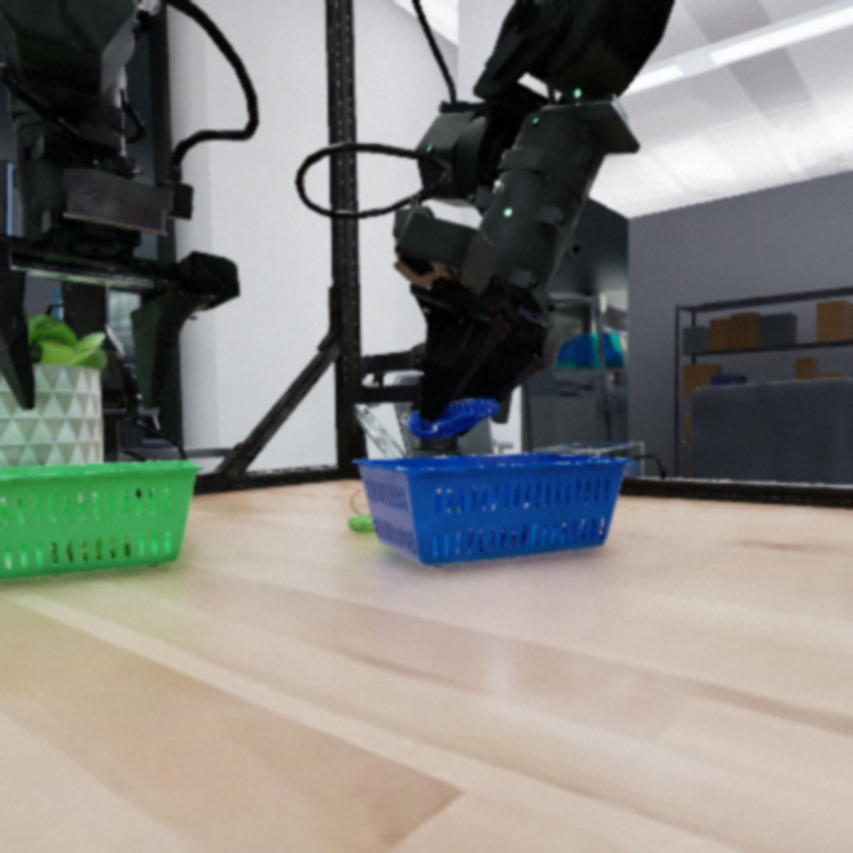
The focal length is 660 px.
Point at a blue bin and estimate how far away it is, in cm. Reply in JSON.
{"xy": [413, 516], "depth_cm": 36.4}
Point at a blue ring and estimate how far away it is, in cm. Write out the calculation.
Pixel: (470, 413)
Edges: (410, 429), (498, 406)
Apparent size = sqrt((498 - 410)^2 + (429 - 406)^2) = 91 px
Physical size ≈ 5.7 cm
Distance from the camera = focal length * physical size / apparent size = 660 * 5.7 / 91 = 41.3 cm
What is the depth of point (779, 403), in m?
1.562
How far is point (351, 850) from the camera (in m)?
0.130
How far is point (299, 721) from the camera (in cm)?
18.7
